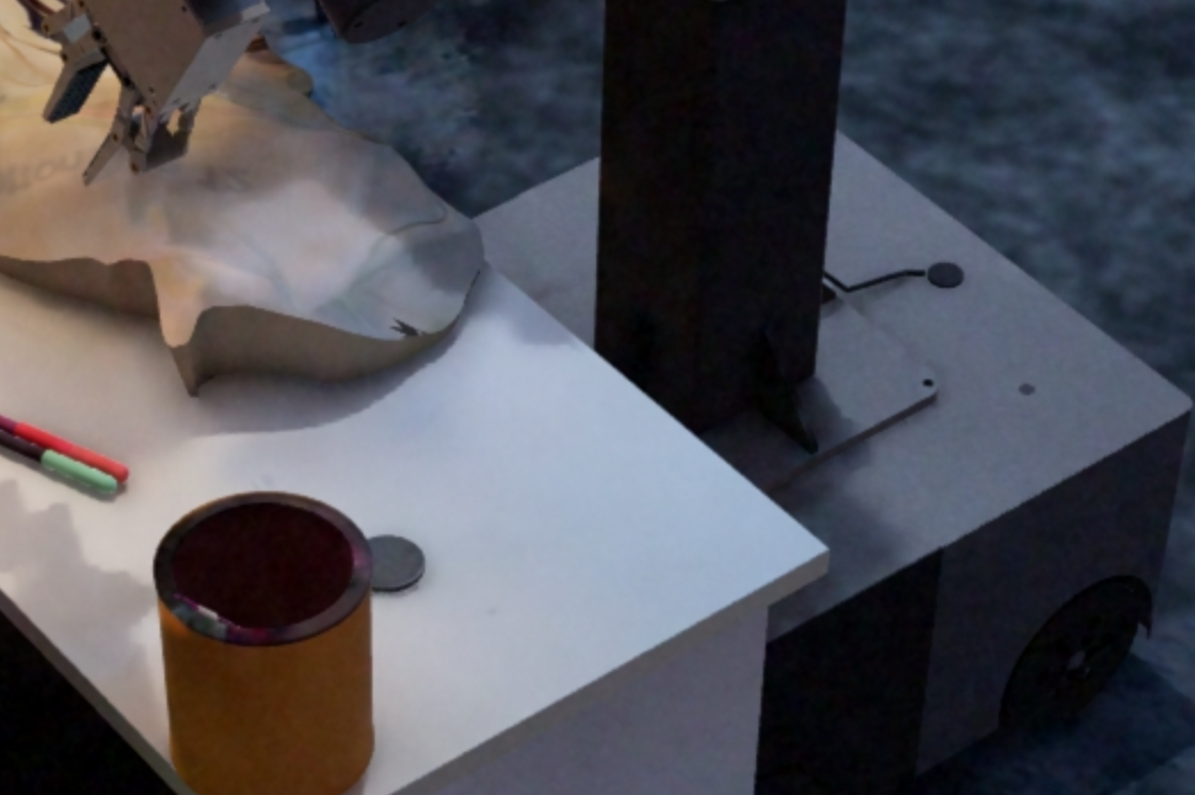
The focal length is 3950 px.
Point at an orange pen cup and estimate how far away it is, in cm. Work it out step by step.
Location: (305, 732)
Edge pixels: (162, 654), (372, 651)
Size in the image = sqrt((372 - 162)^2 + (654 - 651)^2) = 210 px
Physical size: about 10.4 cm
Distance = focal length * physical size / size in the image = 3950 * 10.4 / 210 = 195.6 cm
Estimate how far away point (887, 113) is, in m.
3.61
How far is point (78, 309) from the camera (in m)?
2.27
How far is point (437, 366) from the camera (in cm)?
224.2
